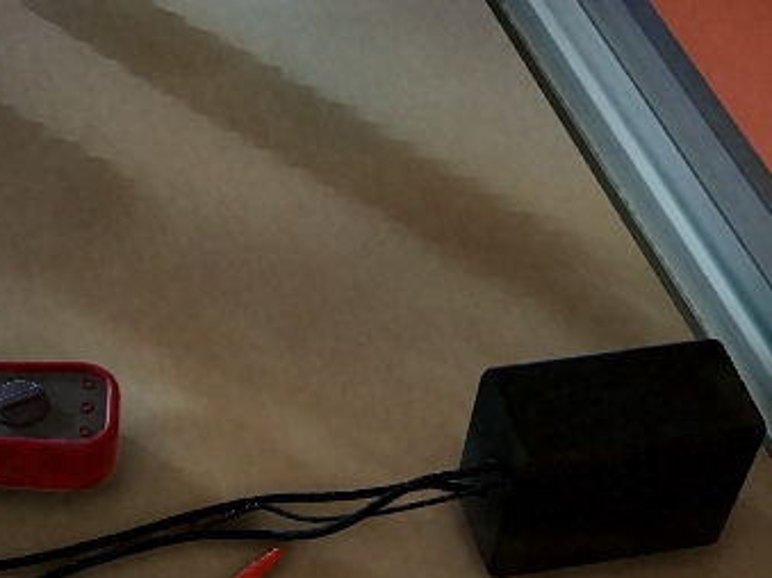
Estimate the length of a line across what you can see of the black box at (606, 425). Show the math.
Actual span ≈ 12.2 cm
Opposite edges: (596, 353), (626, 559)
Apparent span = √((626 - 596)² + (559 - 353)²) = 208 px
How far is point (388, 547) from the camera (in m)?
1.026
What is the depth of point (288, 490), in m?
1.047
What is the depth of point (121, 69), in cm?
128.1
